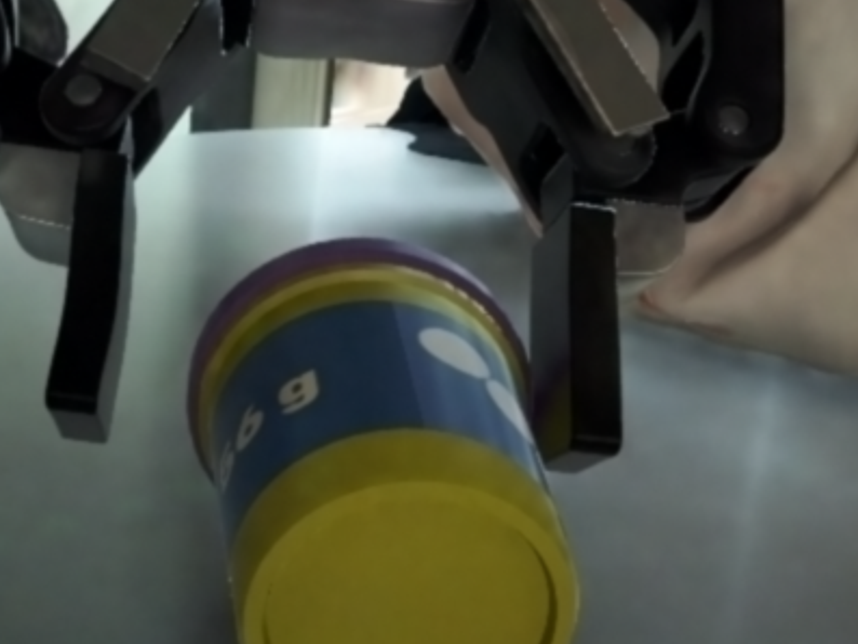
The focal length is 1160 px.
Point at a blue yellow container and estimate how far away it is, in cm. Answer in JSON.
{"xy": [344, 547], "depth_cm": 12.3}
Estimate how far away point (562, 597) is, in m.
0.126
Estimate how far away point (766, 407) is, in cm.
27.1
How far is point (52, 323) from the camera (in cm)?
28.5
